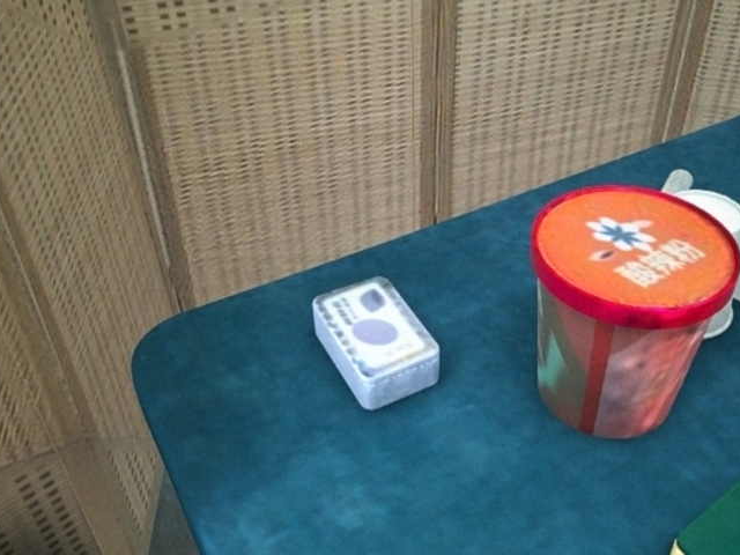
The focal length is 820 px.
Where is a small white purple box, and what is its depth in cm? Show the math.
Pixel: (372, 360)
Endpoints: (336, 365), (415, 315)
Size in the image = √((415 − 336)² + (365 − 315)²) = 93 px
Physical size ≈ 6.2 cm
Depth = focal length × physical size / size in the image = 820 × 6.2 / 93 = 54.7 cm
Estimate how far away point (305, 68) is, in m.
1.307
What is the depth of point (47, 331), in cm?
89.0
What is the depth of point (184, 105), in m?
1.286
